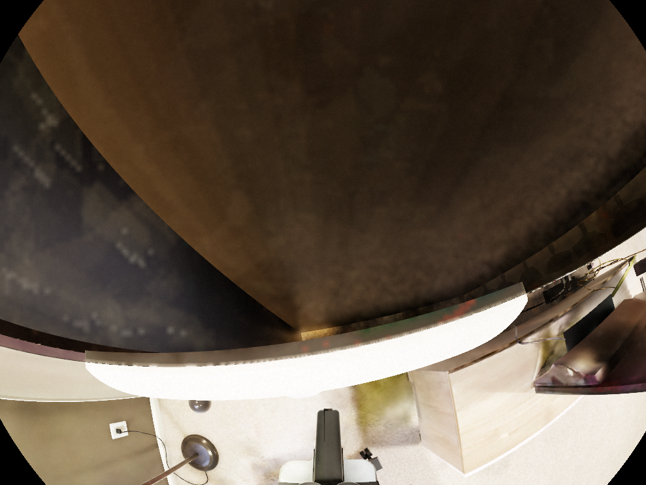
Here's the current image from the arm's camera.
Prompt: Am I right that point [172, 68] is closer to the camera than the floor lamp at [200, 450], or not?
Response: yes

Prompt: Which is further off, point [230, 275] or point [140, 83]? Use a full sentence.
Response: Looking at point [230, 275] and point [140, 83], the one further back is point [230, 275].

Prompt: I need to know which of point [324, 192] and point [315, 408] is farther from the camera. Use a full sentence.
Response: Of the two, point [324, 192] and point [315, 408], the farther is point [315, 408].

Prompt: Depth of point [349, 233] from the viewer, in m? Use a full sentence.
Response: Point [349, 233] sits 0.268 meters from the camera.

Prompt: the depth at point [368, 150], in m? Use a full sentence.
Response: Point [368, 150] has a depth from the camera of 0.158 meters.

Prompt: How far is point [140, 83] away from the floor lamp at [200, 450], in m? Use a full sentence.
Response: From point [140, 83] to the floor lamp at [200, 450] it is 1.456 meters.

